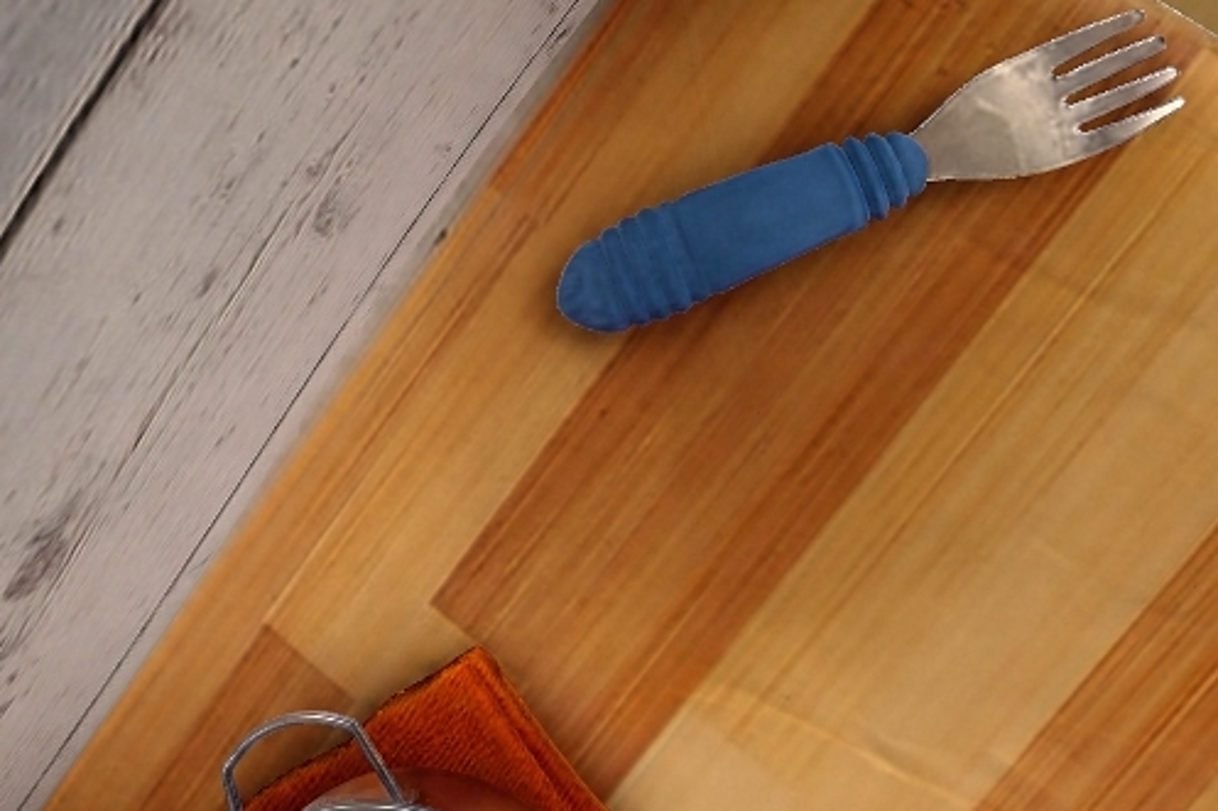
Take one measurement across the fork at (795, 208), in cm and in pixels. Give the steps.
Real size ~ 11.6 cm
Edges: (556, 304), (1065, 101)
Size in the image = sqrt((1065 - 556)**2 + (304 - 101)**2) = 548 px
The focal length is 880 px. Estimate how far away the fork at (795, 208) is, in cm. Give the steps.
Depth = focal length * real size / size in the image = 880 * 11.6 / 548 = 18.6 cm
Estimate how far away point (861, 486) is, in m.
0.19
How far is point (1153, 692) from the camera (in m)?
0.18
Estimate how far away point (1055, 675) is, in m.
0.19
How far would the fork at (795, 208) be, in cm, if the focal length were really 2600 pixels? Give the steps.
Depth = focal length * real size / size in the image = 2600 * 11.6 / 548 = 55.0 cm
